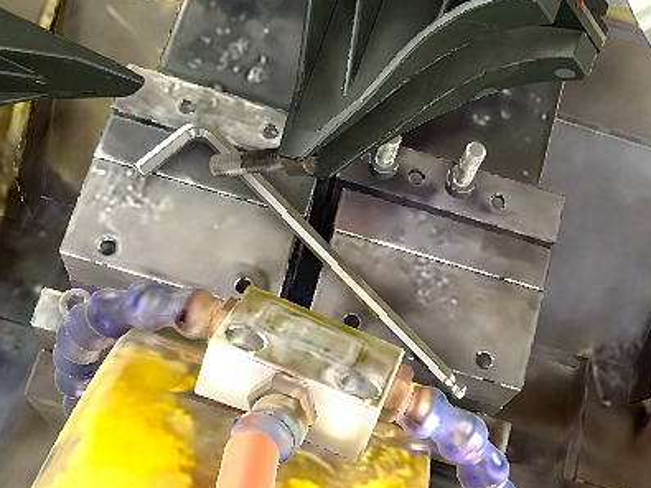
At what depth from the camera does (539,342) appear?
1.060m

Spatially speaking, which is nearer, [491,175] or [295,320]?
[295,320]

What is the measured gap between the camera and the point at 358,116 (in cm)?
45.6

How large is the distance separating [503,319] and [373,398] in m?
0.280

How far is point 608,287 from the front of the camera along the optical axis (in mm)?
1026

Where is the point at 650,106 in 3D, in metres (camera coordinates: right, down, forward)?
(0.255, -0.108, 0.912)

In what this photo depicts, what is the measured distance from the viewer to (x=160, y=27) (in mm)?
976

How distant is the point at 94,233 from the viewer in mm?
592

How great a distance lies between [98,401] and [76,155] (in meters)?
0.753

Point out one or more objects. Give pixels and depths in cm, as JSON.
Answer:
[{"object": "bolt", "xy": [246, 167], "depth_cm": 48.8}, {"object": "blue coolant hose", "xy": [485, 478], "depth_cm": 34.3}, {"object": "silver coolant manifold block", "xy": [361, 361], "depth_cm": 33.2}]

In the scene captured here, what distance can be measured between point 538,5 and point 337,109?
0.090 m

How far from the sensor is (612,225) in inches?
39.27

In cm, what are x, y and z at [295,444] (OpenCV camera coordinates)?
(-0.8, 5.3, 30.6)

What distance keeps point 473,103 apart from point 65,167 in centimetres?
50.2

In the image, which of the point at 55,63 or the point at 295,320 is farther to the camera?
the point at 55,63

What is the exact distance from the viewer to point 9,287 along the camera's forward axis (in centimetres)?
100.9

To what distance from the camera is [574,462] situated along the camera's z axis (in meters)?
1.004
